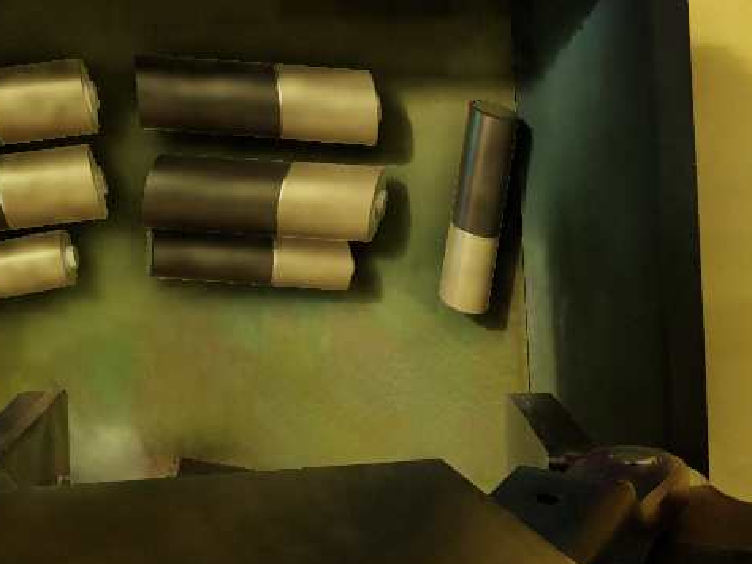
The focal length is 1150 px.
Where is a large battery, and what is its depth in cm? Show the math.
Location: (203, 194)
Edge pixels: (144, 189), (386, 205)
Apparent size = √((386 - 144)² + (205 - 189)²) = 243 px
Real size ≈ 4.9 cm
Distance from the camera = focal length · real size / apparent size = 1150 · 4.9 / 243 = 23.2 cm
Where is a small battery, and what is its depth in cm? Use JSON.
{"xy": [22, 266], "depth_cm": 23.8}
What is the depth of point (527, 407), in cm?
15.9
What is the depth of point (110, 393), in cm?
25.0
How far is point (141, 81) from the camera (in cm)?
23.2
